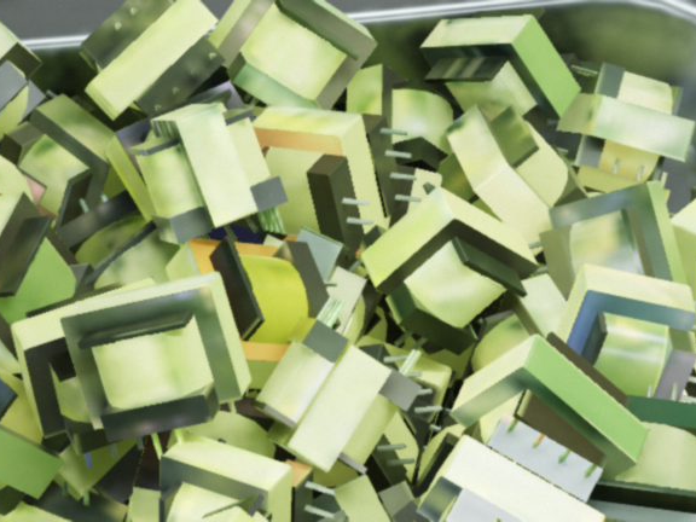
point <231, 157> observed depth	0.44 m.
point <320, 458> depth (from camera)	0.42 m.
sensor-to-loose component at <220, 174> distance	0.44 m.
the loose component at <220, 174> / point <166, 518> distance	0.06 m.
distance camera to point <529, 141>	0.48 m.
